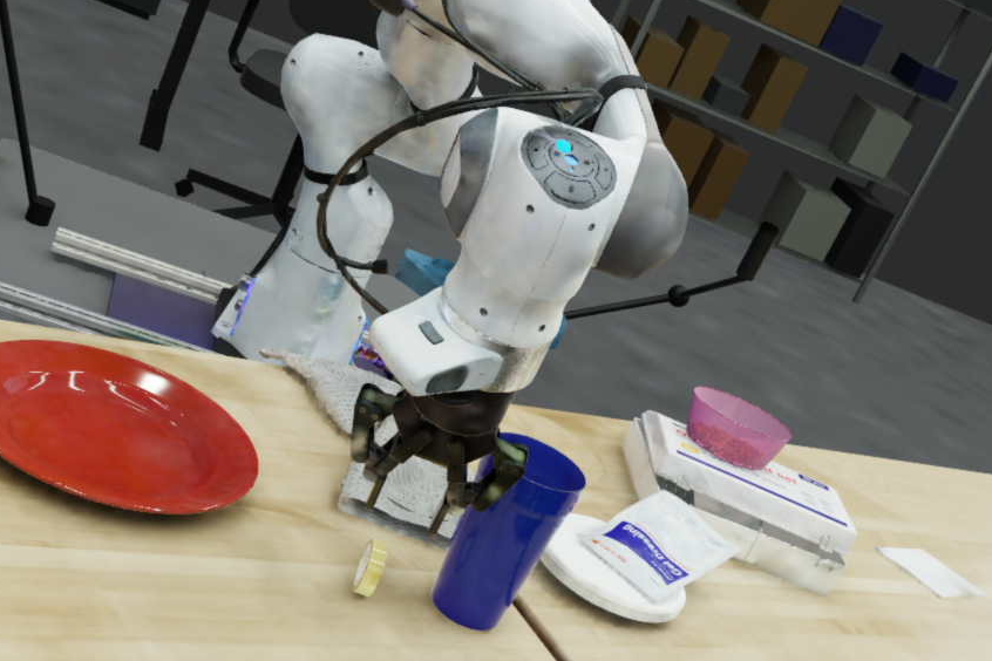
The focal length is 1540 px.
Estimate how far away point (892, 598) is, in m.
1.735
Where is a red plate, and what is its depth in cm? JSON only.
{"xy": [53, 421], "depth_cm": 128.2}
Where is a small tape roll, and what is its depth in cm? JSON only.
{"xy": [364, 579], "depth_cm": 122.8}
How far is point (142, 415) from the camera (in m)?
1.359
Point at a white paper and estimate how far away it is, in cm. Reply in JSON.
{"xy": [925, 564], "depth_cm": 187.2}
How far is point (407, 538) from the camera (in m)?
1.372
